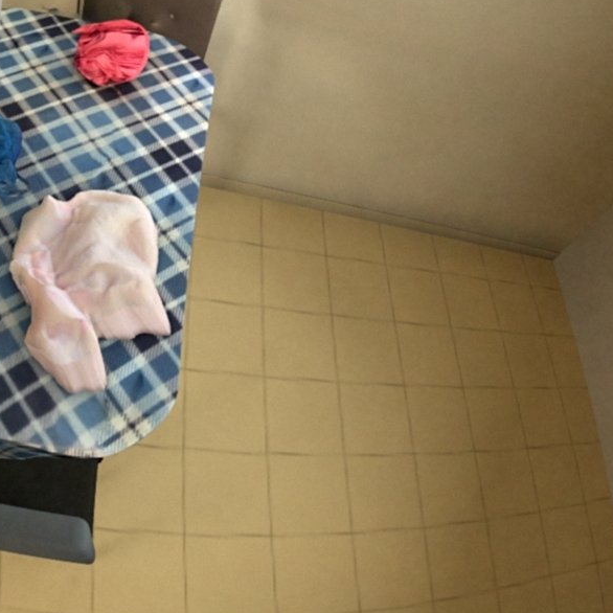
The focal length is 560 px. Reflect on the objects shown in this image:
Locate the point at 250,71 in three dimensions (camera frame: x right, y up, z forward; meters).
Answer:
(-0.208, 0.834, 1.876)

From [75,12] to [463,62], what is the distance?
1391mm

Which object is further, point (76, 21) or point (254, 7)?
point (254, 7)

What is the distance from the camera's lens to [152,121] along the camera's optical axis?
1.305 m

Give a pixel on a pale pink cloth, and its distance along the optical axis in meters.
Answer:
(103, 294), 0.991 meters

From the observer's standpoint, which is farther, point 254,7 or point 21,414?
point 254,7

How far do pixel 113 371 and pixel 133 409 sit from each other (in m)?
0.080

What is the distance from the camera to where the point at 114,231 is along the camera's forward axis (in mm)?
1083

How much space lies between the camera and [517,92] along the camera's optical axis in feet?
6.413

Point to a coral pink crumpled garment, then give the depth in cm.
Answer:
[119,50], 131.8 cm

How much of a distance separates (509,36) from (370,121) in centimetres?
64.2

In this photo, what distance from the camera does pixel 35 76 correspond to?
1.240m

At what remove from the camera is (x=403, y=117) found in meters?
2.083

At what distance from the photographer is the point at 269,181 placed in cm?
240.4

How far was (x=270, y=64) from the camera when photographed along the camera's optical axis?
1.849 meters

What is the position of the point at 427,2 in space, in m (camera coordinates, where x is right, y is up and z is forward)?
(0.393, 0.991, 1.620)

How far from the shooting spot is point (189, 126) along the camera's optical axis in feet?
4.399

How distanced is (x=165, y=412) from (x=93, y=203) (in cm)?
46.5

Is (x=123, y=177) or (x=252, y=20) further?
(x=252, y=20)
